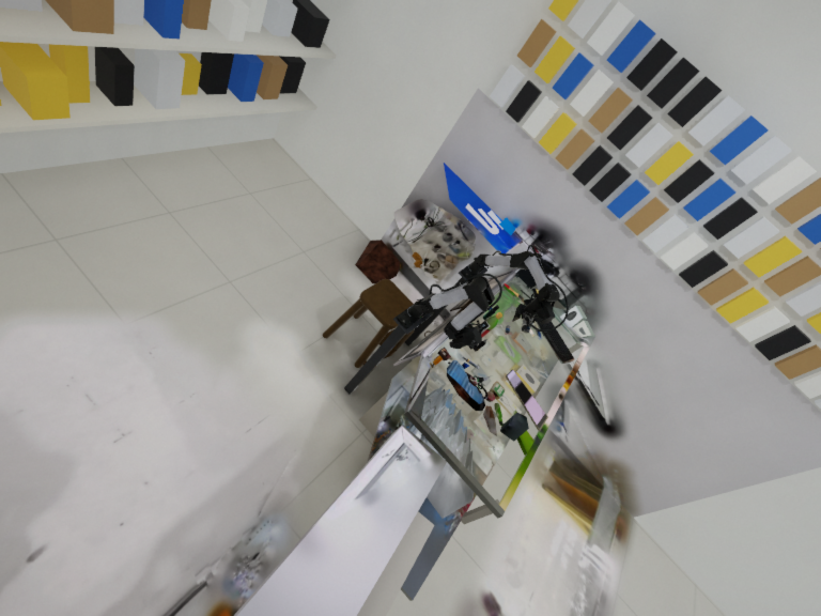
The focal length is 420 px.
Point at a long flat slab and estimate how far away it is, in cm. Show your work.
Pixel: (528, 399)
Opposite edges: (510, 371), (543, 424)
Span in pixels = sqrt((543 - 510)^2 + (424 - 371)^2) = 62 px
Actual span ≈ 28.5 cm
Depth = focal length * actual span / span in pixels = 420 * 28.5 / 62 = 193.1 cm
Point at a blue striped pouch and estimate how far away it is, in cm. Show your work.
Pixel: (454, 368)
Opposite edges: (448, 368), (485, 405)
Span in pixels = sqrt((485 - 448)^2 + (405 - 368)^2) = 52 px
Actual span ≈ 24.1 cm
Depth = focal length * actual span / span in pixels = 420 * 24.1 / 52 = 194.7 cm
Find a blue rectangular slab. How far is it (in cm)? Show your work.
Pixel: (504, 239)
Opposite edges: (446, 182), (513, 249)
Span in pixels = sqrt((513 - 446)^2 + (249 - 182)^2) = 95 px
Actual span ≈ 58.4 cm
Depth = focal length * actual span / span in pixels = 420 * 58.4 / 95 = 258.2 cm
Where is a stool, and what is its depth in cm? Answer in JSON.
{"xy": [382, 305], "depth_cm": 236.7}
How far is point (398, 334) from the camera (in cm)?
203.4
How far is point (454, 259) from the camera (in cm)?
293.6
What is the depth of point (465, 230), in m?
2.797
